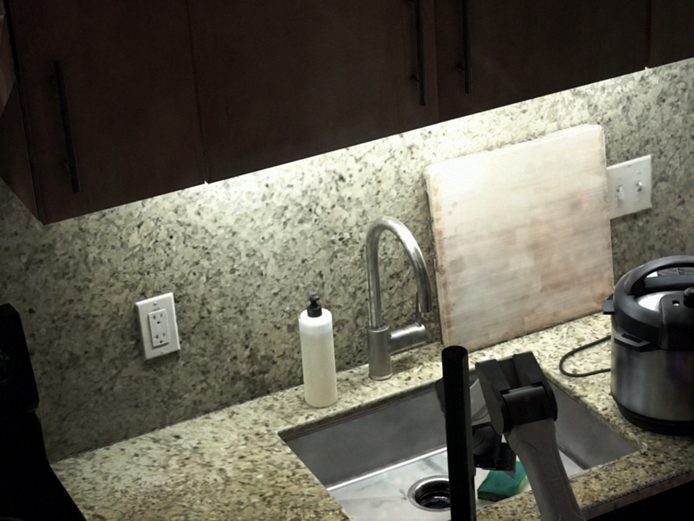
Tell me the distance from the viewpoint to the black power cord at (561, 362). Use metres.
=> 3.16
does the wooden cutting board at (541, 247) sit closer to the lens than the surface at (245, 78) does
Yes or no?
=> No
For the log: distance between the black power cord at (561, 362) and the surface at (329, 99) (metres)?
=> 0.82
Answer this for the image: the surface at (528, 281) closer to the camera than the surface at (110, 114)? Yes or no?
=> No
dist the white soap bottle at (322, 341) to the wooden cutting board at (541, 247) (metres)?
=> 0.49
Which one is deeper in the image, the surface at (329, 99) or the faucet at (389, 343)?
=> faucet at (389, 343)
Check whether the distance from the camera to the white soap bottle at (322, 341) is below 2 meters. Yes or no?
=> No
